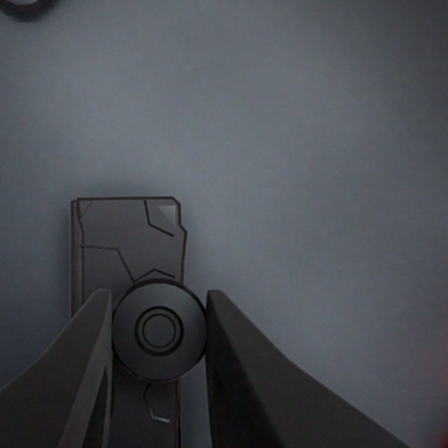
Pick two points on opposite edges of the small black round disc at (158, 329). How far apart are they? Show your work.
True span ≈ 2.0 cm
Edge pixels: (158, 278), (158, 382)
Span in the image = 382 - 278 = 104 px
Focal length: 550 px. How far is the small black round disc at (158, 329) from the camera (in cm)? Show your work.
Depth = focal length × true span / span in the image = 550 × 2.0 / 104 = 10.6 cm
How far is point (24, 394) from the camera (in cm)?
6.7
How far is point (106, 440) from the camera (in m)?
0.10
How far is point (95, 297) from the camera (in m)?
0.10
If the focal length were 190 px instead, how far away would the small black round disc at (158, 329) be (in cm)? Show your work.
Depth = focal length × true span / span in the image = 190 × 2.0 / 104 = 3.7 cm
